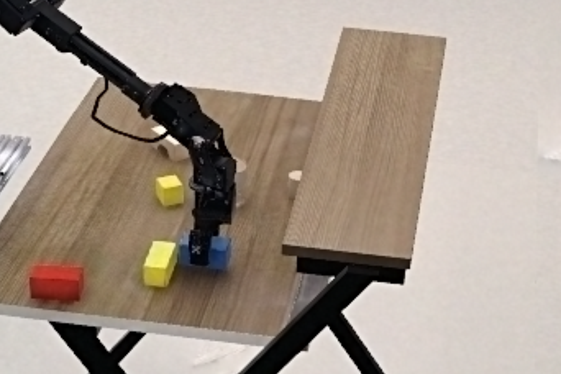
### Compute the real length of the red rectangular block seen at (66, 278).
0.2 feet.

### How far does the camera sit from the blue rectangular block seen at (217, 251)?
5.6 feet.

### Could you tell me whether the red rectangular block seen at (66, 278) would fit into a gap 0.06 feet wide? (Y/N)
N.

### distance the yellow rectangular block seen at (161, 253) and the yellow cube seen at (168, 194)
0.5 feet.

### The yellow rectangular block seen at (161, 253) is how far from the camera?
5.6 feet.

